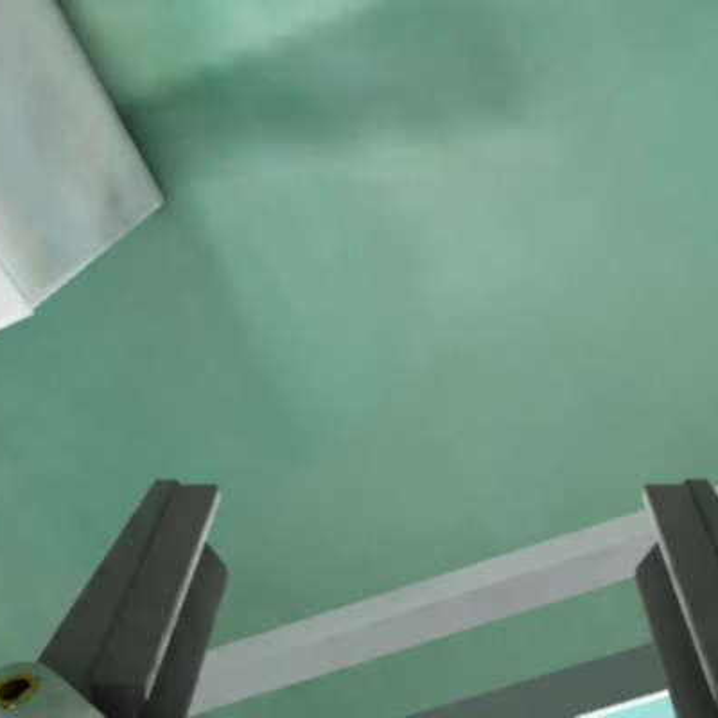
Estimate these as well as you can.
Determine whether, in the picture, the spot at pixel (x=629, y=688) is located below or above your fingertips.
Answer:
below
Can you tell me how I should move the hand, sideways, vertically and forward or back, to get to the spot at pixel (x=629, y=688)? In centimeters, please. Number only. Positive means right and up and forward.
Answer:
6.9, -14.3, 10.5
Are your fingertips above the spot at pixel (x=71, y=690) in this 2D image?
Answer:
yes
